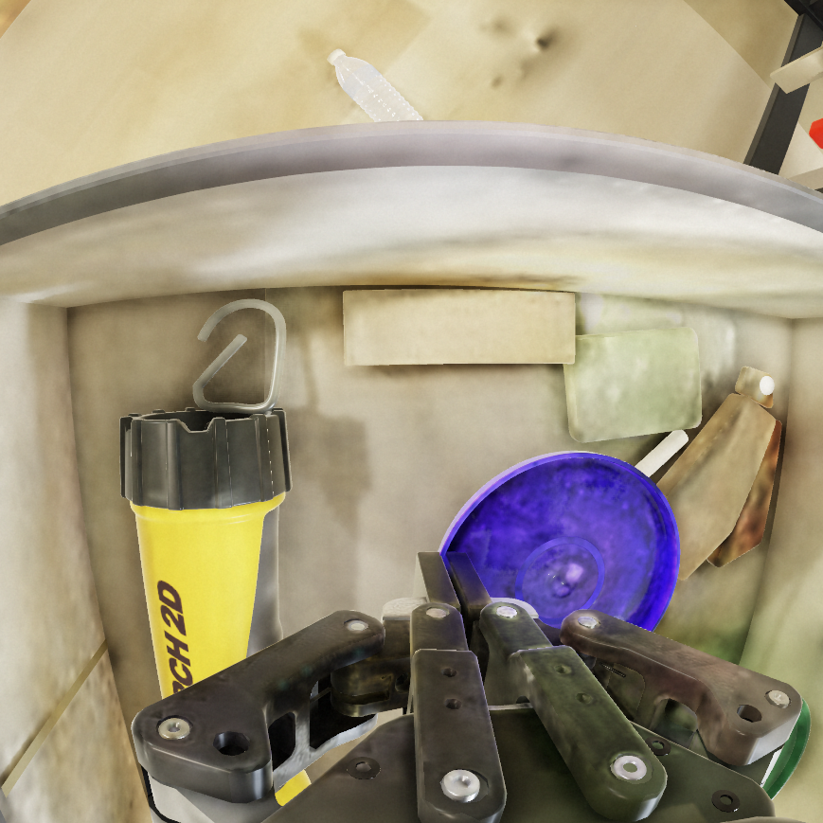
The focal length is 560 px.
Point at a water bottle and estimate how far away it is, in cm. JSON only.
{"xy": [384, 99], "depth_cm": 74.9}
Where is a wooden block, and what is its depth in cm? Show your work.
Pixel: (469, 334)
Edges: (458, 289), (459, 363)
Span in the image = √((459 − 458)² + (363 − 289)²) = 74 px
Real span ≈ 2.4 cm
Depth = focal length × real span ÷ span in the image = 560 × 2.4 ÷ 74 = 18.2 cm
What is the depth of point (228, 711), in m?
0.084
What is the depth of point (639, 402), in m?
0.181
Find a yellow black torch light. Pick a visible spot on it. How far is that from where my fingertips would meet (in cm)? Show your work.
Where the fingertips would meet: pixel (437, 582), depth ≈ 16.5 cm
Yellow black torch light: pixel (218, 456), depth ≈ 14.5 cm
Forward = object depth − fingertip depth = 14.5 − 16.5 = -2.0 cm
Right of the fingertips ≈ -6.2 cm
Down from the fingertips ≈ -3.9 cm
Distance = √(forward² + right² + down²) = √((-2.0)² + (-6.2)² + (-3.9)²) = 7.6 cm
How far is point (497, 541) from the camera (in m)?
0.162
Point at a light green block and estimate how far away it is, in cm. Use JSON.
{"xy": [600, 392], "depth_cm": 18.1}
